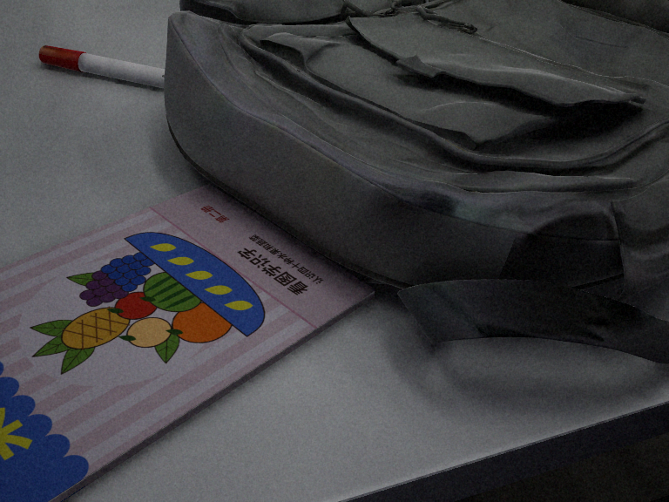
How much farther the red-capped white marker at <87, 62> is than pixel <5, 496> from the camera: 12 in.
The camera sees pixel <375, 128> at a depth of 15 in.
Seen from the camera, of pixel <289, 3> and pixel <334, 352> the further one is pixel <289, 3>.
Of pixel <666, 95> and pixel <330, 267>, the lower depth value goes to pixel <330, 267>.
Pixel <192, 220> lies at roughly 16 in from the camera.
